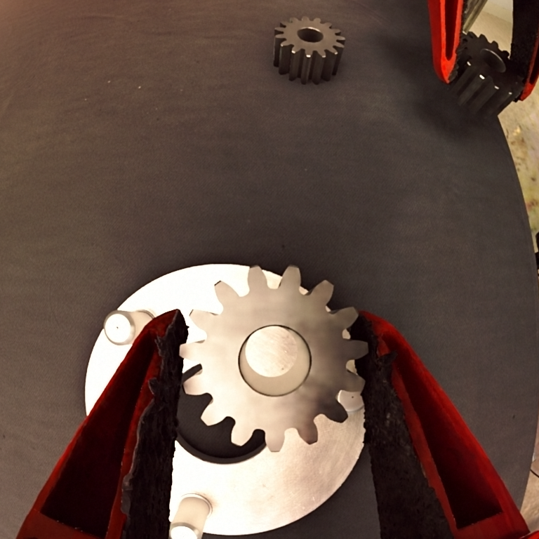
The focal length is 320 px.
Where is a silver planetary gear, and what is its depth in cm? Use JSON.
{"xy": [229, 363], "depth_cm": 6.5}
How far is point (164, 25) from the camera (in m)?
0.183
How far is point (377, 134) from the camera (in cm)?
16.5
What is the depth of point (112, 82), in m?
0.173
